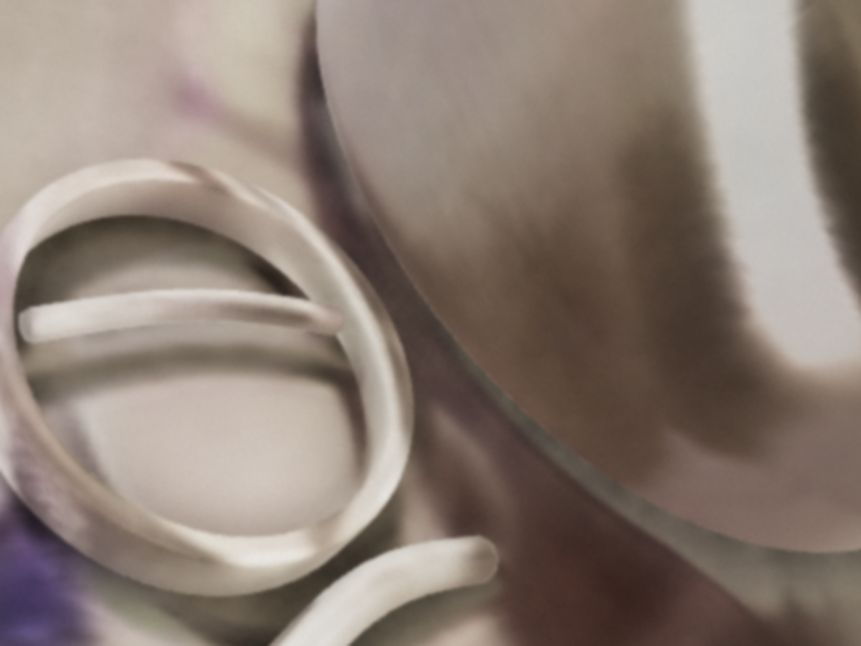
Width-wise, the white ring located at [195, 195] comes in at 7.5 cm.
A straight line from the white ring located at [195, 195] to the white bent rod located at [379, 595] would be 8.0 cm long.
